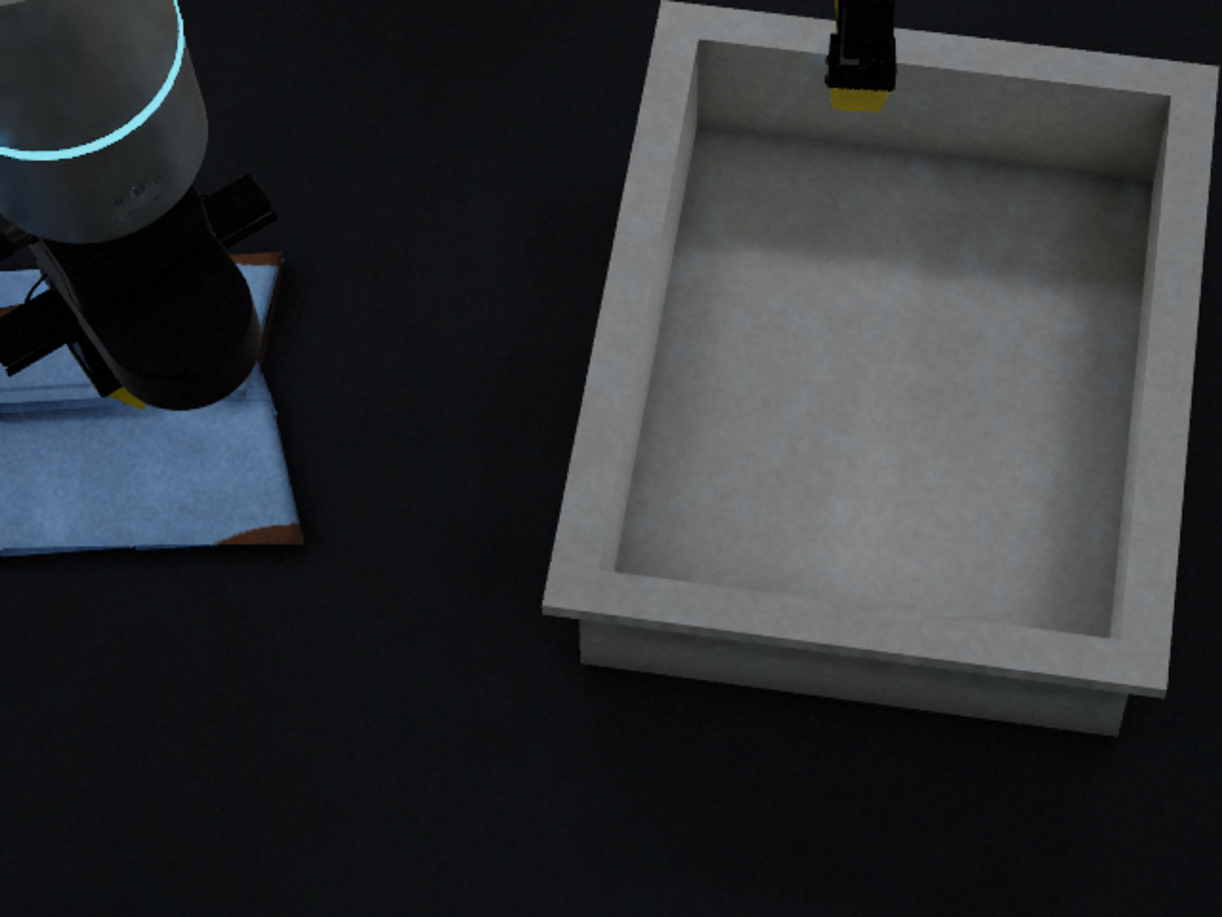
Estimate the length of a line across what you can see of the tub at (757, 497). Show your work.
Physical size ≈ 27.7 cm
Edges: (595, 333), (1191, 404)
Size in pixels = √((1191 - 595)² + (404 - 333)²) = 600 px
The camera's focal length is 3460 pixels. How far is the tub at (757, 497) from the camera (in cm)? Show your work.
Distance = focal length · physical size / size in pixels = 3460 · 27.7 / 600 = 159.7 cm
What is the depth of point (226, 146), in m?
1.769
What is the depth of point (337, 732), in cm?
158.7
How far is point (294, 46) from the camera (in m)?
1.804
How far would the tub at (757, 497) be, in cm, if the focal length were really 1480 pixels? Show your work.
Distance = focal length · physical size / size in pixels = 1480 · 27.7 / 600 = 68.3 cm
